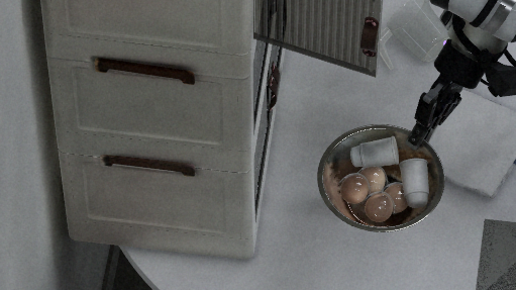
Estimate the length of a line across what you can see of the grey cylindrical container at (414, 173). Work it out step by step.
Actual size ≈ 7.5 cm
Edges: (413, 158), (415, 208)
Apparent size = √((415 − 413)² + (208 − 158)²) = 50 px
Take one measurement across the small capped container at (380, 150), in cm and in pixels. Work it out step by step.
Actual size ≈ 7.3 cm
Edges: (350, 157), (397, 150)
Apparent size = √((397 − 350)² + (157 − 150)²) = 48 px
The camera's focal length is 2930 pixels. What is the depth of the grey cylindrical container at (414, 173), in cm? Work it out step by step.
Depth = focal length × actual size / apparent size = 2930 × 7.5 / 50 = 439.5 cm
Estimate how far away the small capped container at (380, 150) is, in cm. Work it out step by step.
Depth = focal length × actual size / apparent size = 2930 × 7.3 / 48 = 445.6 cm
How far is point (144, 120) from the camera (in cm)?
434.8
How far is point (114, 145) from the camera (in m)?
4.414
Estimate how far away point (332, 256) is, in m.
4.685
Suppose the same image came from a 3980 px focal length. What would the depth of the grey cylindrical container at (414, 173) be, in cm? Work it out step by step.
Depth = focal length × actual size / apparent size = 3980 × 7.5 / 50 = 597.0 cm
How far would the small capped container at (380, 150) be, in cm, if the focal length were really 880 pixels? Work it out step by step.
Depth = focal length × actual size / apparent size = 880 × 7.3 / 48 = 133.8 cm
